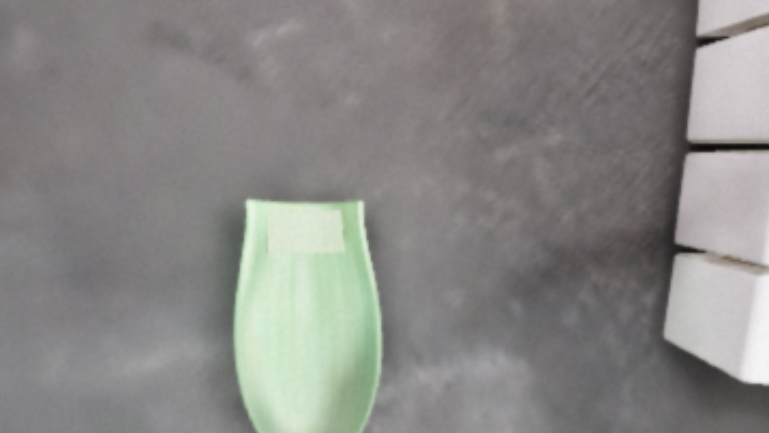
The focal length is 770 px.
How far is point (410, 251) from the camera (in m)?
0.180
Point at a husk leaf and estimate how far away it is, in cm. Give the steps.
Position in the image: (309, 401)
Edge pixels: (233, 337), (381, 337)
Apparent size = 381 − 233 = 148 px
Actual size ≈ 3.4 cm
Distance from the camera = focal length × actual size ÷ apparent size = 770 × 3.4 ÷ 148 = 17.7 cm
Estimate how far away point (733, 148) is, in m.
0.175
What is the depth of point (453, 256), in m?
0.180
